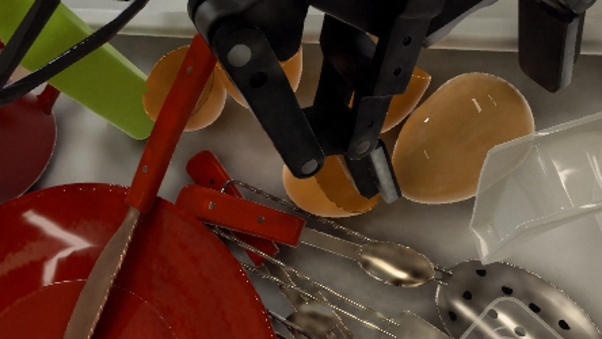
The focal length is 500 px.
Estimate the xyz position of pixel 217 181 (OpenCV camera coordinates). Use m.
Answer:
(-0.043, 0.006, 0.260)

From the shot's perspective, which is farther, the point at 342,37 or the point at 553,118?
the point at 553,118

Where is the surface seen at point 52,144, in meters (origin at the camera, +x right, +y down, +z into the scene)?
(-0.151, -0.015, 0.312)

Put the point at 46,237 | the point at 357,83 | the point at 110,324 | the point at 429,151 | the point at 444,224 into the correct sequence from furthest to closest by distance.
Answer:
1. the point at 46,237
2. the point at 110,324
3. the point at 444,224
4. the point at 429,151
5. the point at 357,83

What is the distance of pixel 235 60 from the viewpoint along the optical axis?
0.393 feet

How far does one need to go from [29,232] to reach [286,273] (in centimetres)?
14.9

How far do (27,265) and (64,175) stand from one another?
2.29 inches

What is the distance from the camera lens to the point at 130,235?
0.803ft

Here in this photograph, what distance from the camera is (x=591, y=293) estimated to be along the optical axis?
0.194 meters

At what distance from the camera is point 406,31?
13.4 cm

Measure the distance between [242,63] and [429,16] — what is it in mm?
51

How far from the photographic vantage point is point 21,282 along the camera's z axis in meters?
0.276

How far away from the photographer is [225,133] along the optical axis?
0.282 metres

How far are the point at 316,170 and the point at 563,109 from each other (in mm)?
135

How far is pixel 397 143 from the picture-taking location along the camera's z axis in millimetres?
210

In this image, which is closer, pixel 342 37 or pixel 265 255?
pixel 342 37

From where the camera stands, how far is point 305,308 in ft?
0.736
